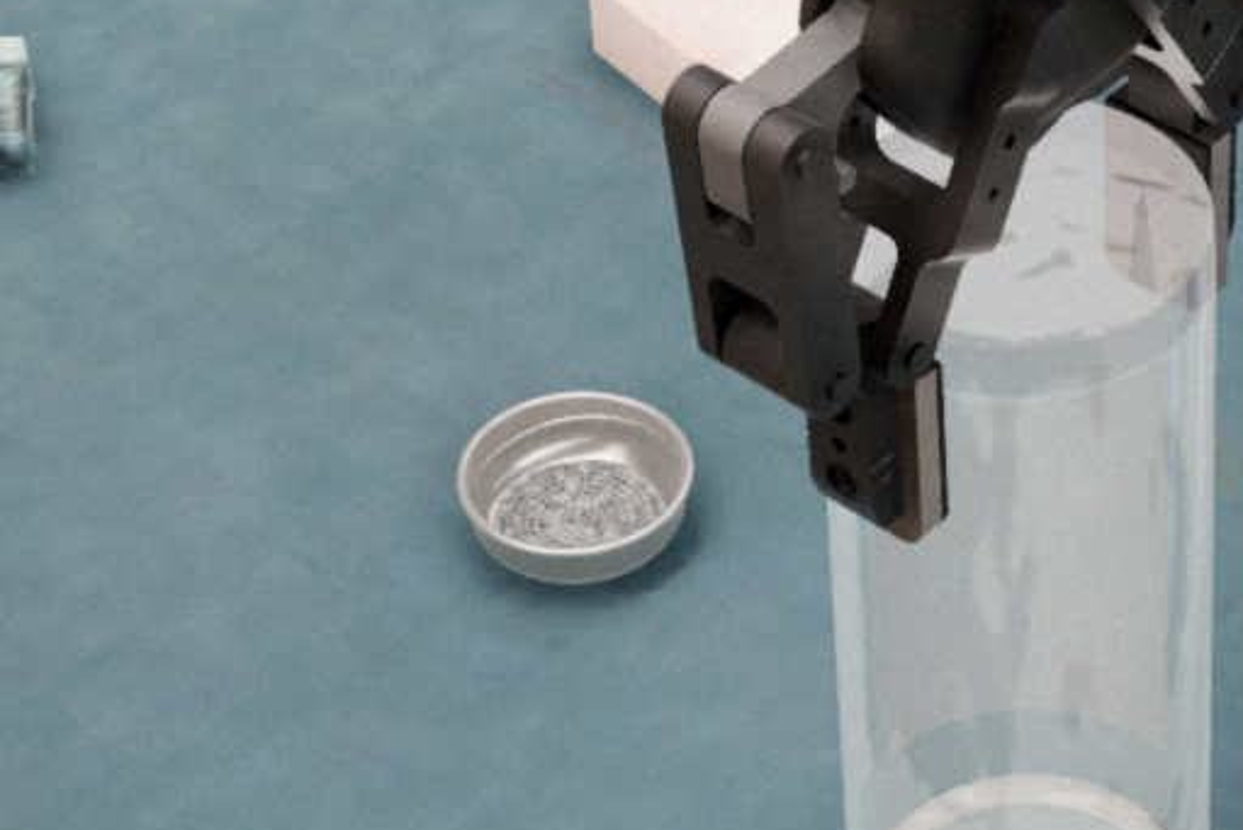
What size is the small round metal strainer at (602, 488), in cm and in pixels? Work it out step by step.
Actual span ≈ 5.0 cm
Endpoints: (457, 488), (690, 488)
Span in pixels = 690 − 457 = 233 px
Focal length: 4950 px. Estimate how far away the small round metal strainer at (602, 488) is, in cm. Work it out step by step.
Distance = focal length × actual span ÷ span in pixels = 4950 × 5.0 ÷ 233 = 106.2 cm
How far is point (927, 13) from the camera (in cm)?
74.8
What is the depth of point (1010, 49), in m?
0.761
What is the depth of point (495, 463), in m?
1.089
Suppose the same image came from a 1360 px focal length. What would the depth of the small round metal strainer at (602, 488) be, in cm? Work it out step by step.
Distance = focal length × actual span ÷ span in pixels = 1360 × 5.0 ÷ 233 = 29.2 cm
